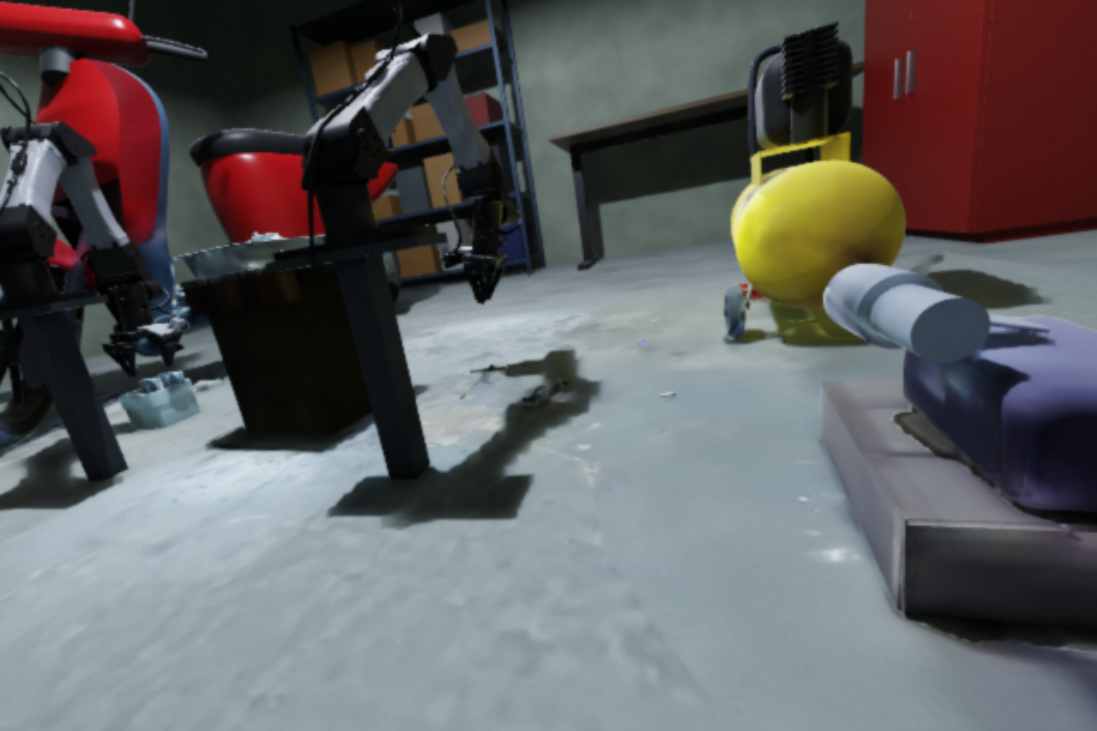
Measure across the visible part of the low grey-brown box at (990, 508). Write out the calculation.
True span ≈ 21.2 cm
Edges: (981, 617), (1006, 316)
Span in pixels = √((1006 − 981)² + (617 − 316)²) = 302 px
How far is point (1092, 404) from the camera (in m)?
0.271
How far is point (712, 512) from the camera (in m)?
0.468
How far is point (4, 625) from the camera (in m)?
0.485
